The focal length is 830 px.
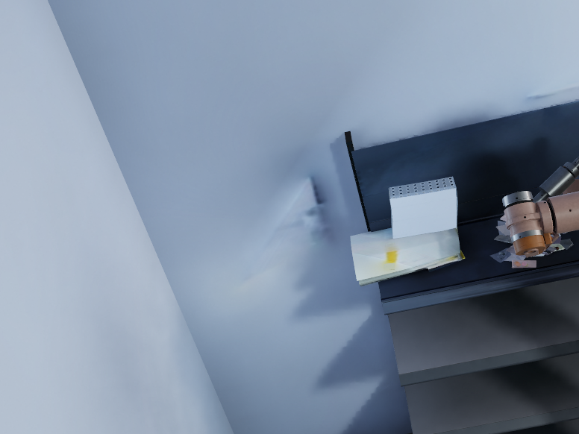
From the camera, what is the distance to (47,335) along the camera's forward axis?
1.976 metres

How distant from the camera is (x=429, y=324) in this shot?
298.2 centimetres

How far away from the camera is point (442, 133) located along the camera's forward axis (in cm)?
264.5

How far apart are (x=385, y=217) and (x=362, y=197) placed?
115mm

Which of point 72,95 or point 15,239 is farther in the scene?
point 72,95

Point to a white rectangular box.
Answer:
(436, 206)

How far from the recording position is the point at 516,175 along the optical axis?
9.009 ft

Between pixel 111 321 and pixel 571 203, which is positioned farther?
pixel 111 321

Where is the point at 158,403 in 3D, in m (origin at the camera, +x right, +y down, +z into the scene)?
(-0.416, 0.593, 2.676)

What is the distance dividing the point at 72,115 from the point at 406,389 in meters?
1.637

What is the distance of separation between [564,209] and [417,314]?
44.05 inches

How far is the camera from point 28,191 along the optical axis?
204.0 centimetres

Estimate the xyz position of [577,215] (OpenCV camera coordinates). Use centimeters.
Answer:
(69.7, -0.3, 199.5)

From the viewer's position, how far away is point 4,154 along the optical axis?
1948mm

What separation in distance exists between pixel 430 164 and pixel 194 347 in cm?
119.3

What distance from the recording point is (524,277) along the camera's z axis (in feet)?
8.460

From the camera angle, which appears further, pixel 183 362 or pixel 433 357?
pixel 183 362

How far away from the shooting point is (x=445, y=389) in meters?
3.163
